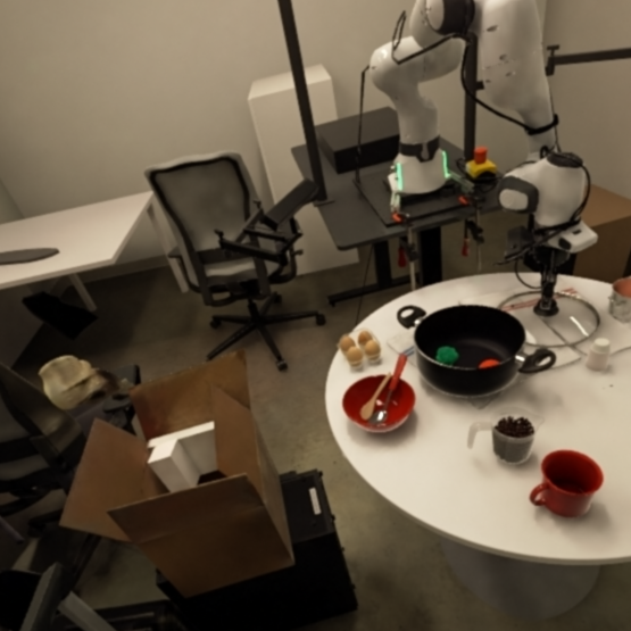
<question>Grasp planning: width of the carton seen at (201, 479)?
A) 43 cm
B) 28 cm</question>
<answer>A)</answer>
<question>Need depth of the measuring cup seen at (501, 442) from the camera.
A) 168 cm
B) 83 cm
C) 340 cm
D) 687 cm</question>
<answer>B)</answer>
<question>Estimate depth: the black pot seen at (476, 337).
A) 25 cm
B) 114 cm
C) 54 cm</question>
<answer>B)</answer>
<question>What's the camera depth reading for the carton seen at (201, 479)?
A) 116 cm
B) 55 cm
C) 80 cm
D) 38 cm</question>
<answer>A)</answer>
